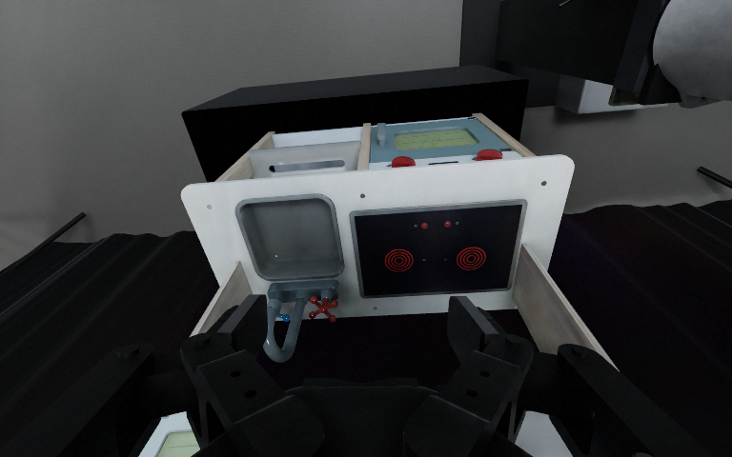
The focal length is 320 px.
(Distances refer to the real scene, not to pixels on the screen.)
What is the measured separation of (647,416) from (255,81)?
4.279ft

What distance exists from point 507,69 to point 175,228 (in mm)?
1537

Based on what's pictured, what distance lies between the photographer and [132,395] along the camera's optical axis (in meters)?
0.09

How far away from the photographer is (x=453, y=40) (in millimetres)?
1070

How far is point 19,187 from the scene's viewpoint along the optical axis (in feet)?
4.56

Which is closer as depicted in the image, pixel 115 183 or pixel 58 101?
pixel 58 101

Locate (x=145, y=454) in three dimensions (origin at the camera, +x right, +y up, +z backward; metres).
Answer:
(-0.212, -0.218, -0.306)

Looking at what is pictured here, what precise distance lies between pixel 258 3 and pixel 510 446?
1289mm

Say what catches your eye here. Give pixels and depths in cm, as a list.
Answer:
- sink basin (276, 227): 59.4 cm
- toy kitchen (456, 182): 48.1 cm

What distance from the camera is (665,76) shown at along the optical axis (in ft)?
1.28

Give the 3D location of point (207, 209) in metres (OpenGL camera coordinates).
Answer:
(-0.257, 0.030, -0.515)

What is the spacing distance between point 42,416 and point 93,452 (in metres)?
0.01

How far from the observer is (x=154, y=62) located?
1123 mm

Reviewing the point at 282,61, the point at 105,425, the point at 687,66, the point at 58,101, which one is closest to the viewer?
the point at 105,425

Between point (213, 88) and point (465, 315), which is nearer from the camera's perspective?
point (465, 315)

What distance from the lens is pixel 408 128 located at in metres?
0.74

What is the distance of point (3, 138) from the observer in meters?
1.28

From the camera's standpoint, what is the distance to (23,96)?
1.19 m
